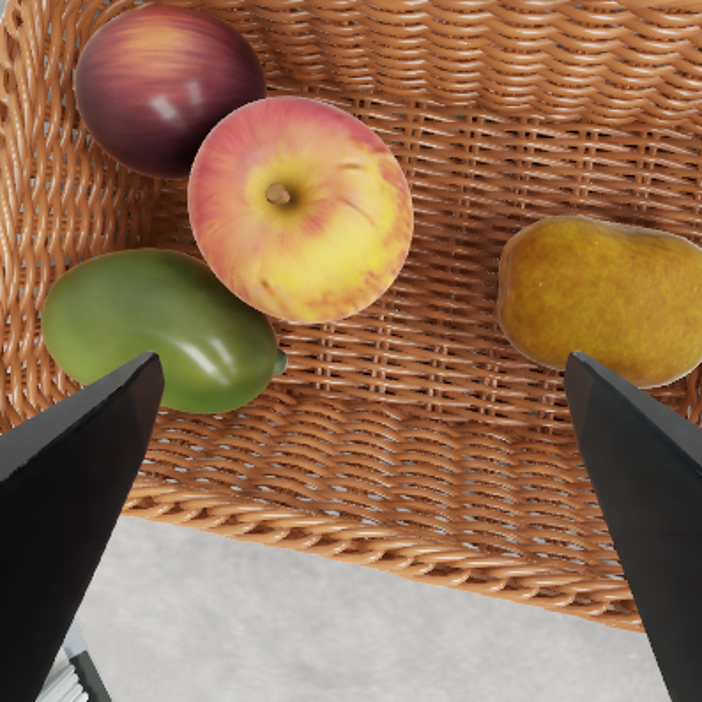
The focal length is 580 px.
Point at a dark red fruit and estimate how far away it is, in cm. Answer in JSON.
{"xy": [172, 96], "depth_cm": 18.7}
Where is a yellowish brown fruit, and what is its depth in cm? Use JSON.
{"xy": [616, 294], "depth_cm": 17.4}
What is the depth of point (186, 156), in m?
0.200
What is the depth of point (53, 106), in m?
0.208
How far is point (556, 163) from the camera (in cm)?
22.7
